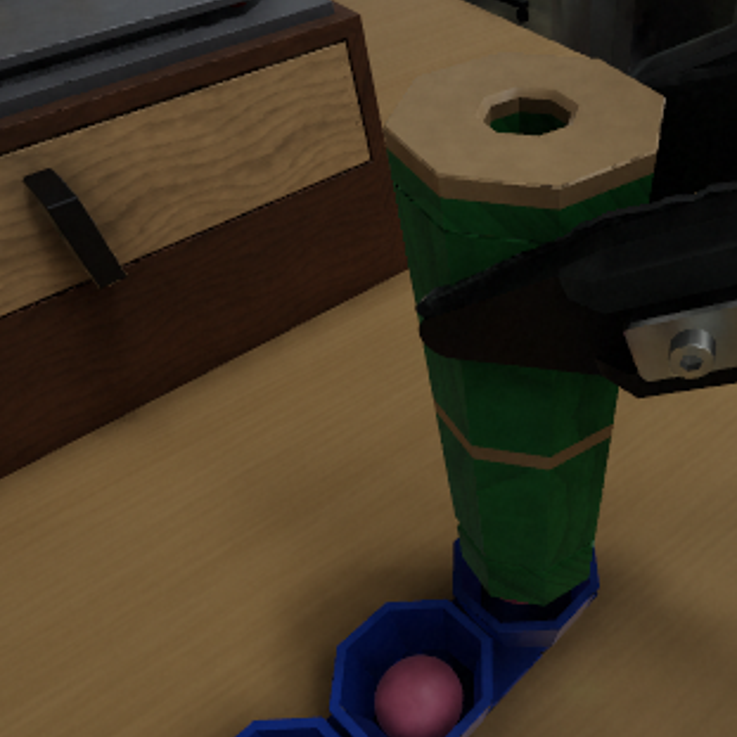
please estimate depth for the green octagonal cylinder located at <472, 145>
Round it. Reply in plain English.
=> About 9 cm.
Tell me how much more distant pixel <292, 110> is than pixel <84, 681>. Round it. Reply in plain English.
=> Something like 7 cm.
What distance is pixel <325, 295> from the camera at? Round it. Reply in plain English.
=> 34 cm or so.
For this image, determine the depth of pixel <145, 247>. Round it. Reply in plain English.
=> Roughly 28 cm from the viewpoint.
Need the farther of pixel <221, 439> and pixel <48, 607> from the camera. Reply in plain English.
=> Probably pixel <221, 439>.
